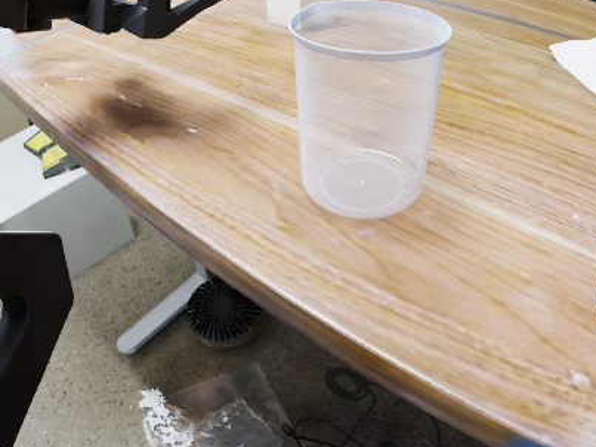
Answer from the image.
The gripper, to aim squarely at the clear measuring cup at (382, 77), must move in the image up.
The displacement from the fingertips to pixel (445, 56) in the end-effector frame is 10.7 centimeters right, 3.4 centimeters up and 36.3 centimeters forward.
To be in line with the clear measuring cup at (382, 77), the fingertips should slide 2.0 centimeters right.
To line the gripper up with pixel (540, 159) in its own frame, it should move 13.8 centimeters right and 2.8 centimeters down.
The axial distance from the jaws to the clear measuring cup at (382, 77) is 12.1 centimeters.
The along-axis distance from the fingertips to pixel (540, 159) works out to 21.0 centimeters.
